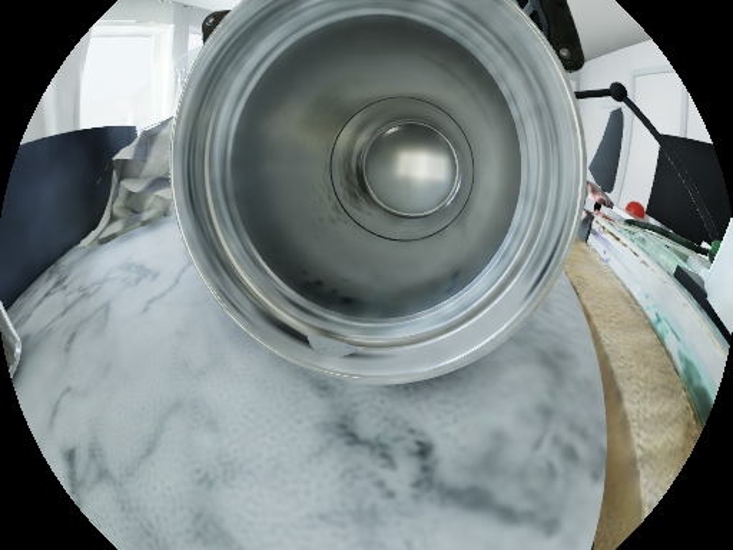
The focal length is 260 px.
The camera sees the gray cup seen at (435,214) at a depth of 5.9 in.
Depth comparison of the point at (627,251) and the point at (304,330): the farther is the point at (627,251).
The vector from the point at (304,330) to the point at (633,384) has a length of 6.2 in.
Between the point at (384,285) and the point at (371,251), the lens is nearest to the point at (384,285).
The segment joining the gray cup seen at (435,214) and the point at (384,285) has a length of 3.2 in.
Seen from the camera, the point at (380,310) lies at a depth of 3.1 in.
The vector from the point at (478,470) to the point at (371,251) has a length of 3.8 in.
